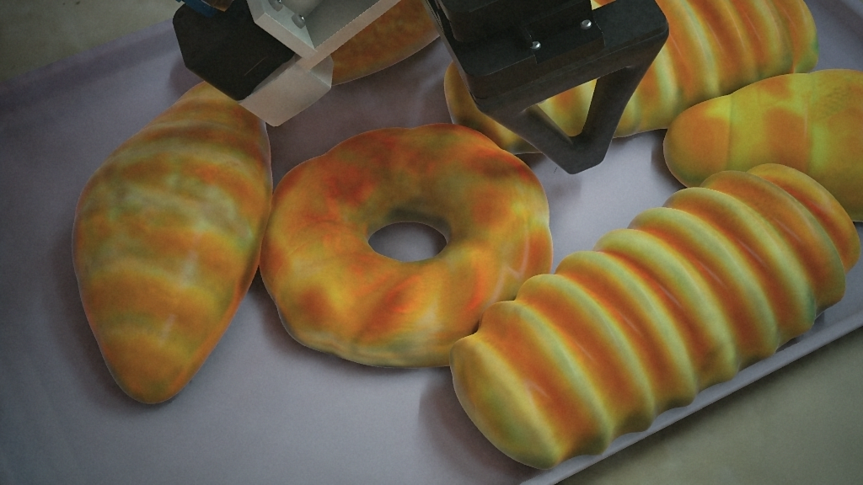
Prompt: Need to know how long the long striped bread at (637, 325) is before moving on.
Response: Approx. 0.149 m

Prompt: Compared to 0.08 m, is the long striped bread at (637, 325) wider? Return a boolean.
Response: False

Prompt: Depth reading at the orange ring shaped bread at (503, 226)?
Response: Approx. 0.504 m

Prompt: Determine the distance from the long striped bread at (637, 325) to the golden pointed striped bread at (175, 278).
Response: Approx. 0.155 m

